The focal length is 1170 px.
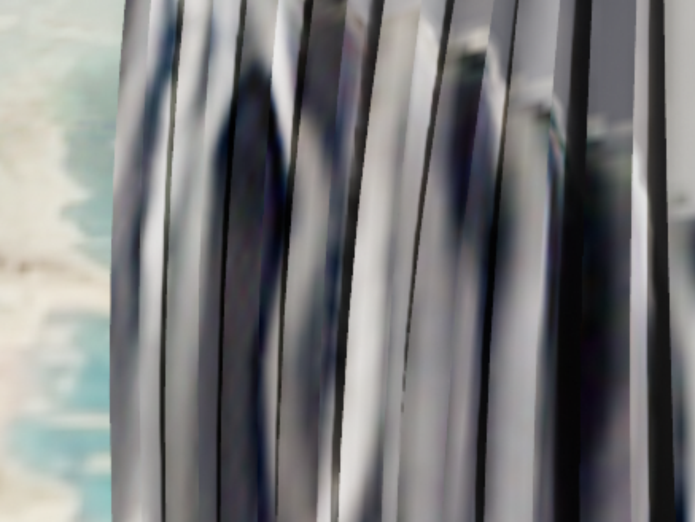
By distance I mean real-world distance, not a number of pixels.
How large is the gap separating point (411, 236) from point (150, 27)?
2.9cm

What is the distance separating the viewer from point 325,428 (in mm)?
81

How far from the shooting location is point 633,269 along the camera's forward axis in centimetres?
8.2

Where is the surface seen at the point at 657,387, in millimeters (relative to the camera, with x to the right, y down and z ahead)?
(23, 9, 84)

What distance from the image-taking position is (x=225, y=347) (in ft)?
0.283

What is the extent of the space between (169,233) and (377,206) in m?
0.017

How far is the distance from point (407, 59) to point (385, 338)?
0.022 meters

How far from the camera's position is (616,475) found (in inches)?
3.04

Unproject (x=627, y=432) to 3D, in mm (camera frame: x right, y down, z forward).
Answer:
(19, 12, 78)

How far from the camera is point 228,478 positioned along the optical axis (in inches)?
3.26

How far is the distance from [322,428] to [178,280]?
0.017 metres

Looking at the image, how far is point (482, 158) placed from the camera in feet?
0.282

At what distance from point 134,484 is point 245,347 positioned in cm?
1.2

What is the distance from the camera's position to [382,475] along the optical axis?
78 mm

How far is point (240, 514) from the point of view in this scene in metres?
0.081

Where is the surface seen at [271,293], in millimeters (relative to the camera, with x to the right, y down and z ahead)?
(-6, 2, 86)

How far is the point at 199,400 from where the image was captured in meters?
0.084
